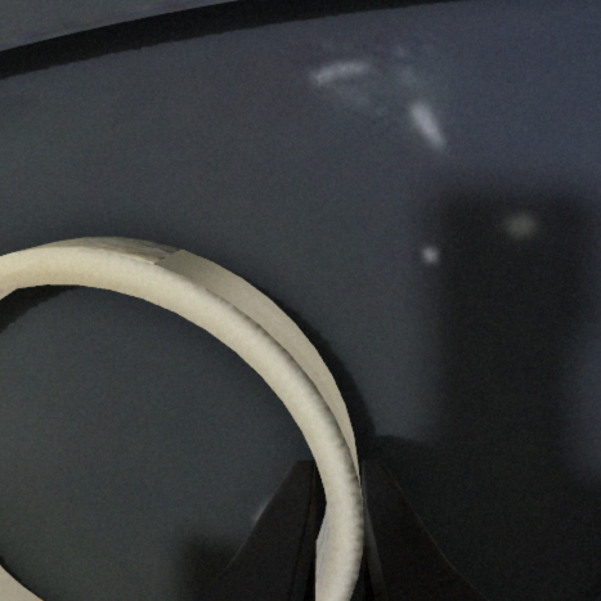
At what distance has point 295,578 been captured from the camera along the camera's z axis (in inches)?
2.71

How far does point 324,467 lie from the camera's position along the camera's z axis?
9.8cm

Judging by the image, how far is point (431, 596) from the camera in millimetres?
63

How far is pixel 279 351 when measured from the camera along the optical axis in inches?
3.72

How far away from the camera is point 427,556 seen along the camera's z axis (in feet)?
0.235

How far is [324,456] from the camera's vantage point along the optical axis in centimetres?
9.7
